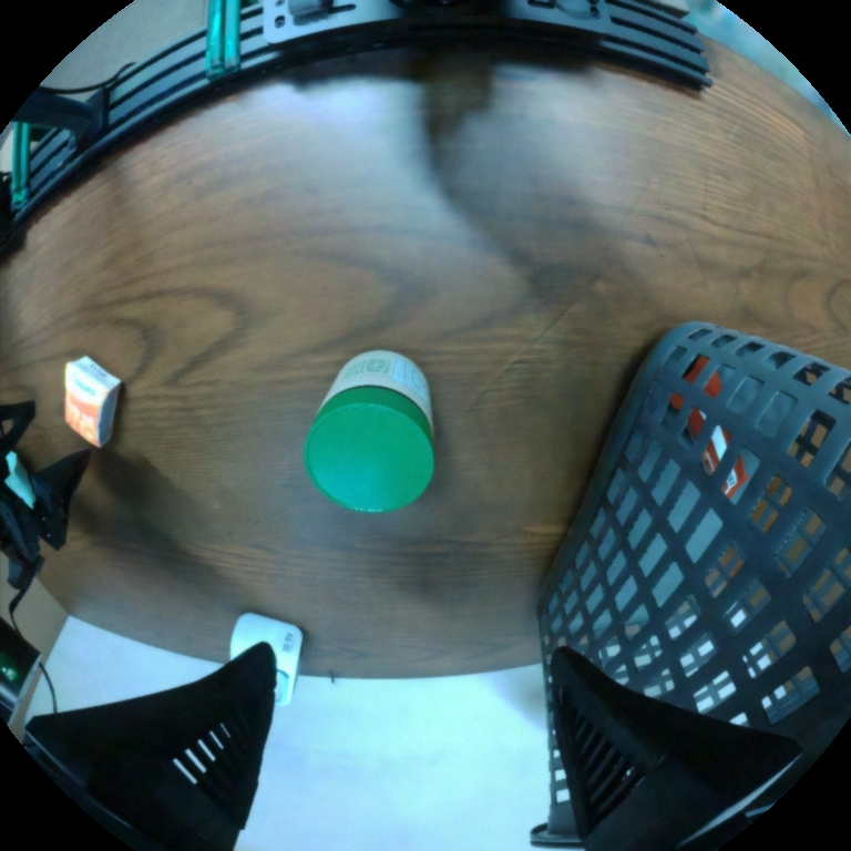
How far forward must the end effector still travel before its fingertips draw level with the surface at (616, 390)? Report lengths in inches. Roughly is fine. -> 7 in.
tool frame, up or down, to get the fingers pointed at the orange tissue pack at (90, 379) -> Up.
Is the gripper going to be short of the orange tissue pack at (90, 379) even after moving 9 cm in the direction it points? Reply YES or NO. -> YES.
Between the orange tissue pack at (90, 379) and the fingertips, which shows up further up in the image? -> The orange tissue pack at (90, 379).
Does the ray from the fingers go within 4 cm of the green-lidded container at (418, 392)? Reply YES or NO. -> NO.
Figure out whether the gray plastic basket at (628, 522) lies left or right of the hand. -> Right.
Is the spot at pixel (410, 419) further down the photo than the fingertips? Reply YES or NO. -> NO.
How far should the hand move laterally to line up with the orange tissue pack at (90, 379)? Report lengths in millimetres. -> Left: 274 mm.
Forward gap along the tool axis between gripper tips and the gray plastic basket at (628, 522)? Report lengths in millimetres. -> 107 mm.
